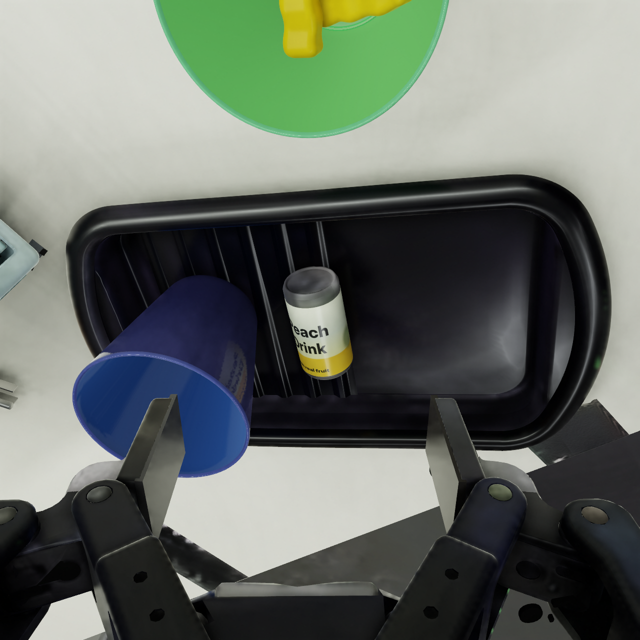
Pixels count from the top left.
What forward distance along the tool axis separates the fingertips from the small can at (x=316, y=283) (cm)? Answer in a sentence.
Moving straight along its axis, the tool tip reaches the level of the small can at (x=316, y=283) after 10.4 cm.
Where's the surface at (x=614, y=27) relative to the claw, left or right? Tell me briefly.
The surface at (x=614, y=27) lies to the gripper's right.
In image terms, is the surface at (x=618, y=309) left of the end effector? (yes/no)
No.
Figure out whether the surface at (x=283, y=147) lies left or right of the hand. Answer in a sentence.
For alignment with the surface at (x=283, y=147), the direction of travel is left.
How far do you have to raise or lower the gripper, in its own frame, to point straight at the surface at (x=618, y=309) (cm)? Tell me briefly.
Shift 1.3 cm down.
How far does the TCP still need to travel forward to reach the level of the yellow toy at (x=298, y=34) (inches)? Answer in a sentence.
Only counting the approach direction, the yellow toy at (x=298, y=34) is forward of the fingertip plane by 2.4 in.
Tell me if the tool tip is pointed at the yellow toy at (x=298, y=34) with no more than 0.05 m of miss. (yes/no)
No.
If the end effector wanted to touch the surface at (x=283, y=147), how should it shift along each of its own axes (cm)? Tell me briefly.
Move 1.2 cm left, 6.1 cm up and 11.3 cm forward.
